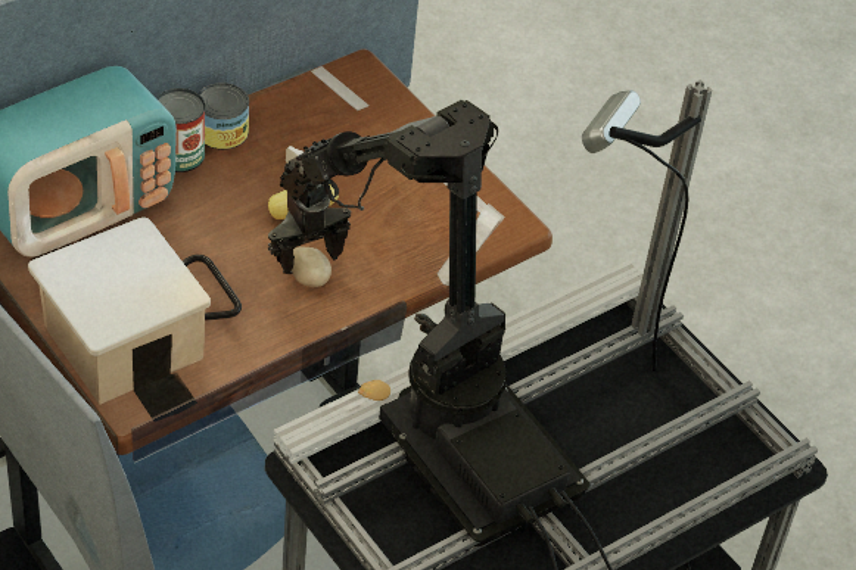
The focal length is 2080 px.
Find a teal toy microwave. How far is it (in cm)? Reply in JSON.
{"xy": [49, 150], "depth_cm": 231.2}
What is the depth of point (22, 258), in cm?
240.5
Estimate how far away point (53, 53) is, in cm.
237.1
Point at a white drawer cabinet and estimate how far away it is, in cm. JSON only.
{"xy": [142, 289], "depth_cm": 224.3}
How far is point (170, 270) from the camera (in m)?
2.26
